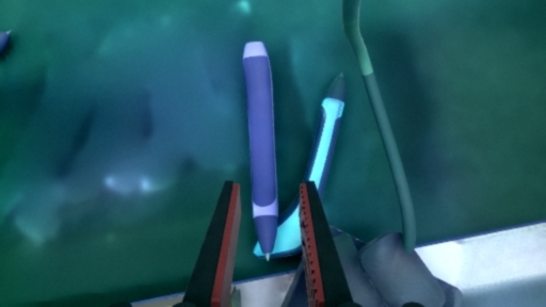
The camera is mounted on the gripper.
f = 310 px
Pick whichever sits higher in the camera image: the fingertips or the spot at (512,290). The fingertips
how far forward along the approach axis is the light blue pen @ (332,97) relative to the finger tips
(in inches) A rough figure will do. 5 in
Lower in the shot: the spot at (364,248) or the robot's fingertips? The spot at (364,248)
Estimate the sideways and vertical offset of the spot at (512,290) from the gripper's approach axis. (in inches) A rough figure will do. Right: 7 in, down: 4 in
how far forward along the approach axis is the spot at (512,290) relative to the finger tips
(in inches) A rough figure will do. 1 in
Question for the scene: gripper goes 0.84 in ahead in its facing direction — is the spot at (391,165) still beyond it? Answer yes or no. Yes
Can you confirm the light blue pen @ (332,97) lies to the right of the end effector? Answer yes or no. Yes
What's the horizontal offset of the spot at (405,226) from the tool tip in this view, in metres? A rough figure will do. Right: 0.09 m
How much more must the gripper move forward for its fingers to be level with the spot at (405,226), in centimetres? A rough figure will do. 2 cm
